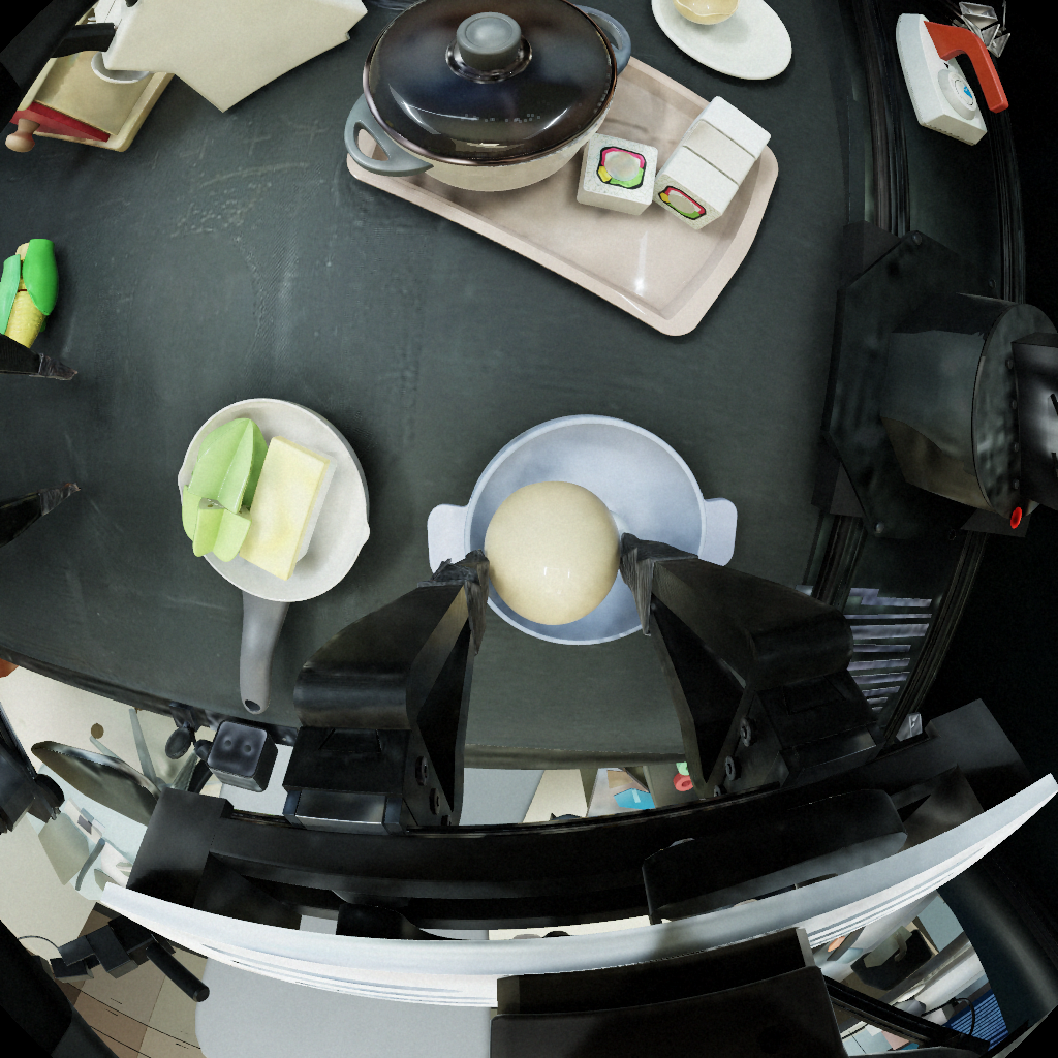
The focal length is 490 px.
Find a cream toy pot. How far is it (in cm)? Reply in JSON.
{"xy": [360, 111], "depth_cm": 16.1}
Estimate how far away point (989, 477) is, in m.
0.174
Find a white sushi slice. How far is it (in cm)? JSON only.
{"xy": [685, 193], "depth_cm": 20.1}
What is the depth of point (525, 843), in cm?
5.6
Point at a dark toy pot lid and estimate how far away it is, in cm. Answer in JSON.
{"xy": [506, 66], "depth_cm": 14.2}
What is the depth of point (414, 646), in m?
0.082
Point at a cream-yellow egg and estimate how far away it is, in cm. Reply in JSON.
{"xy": [568, 567], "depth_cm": 12.4}
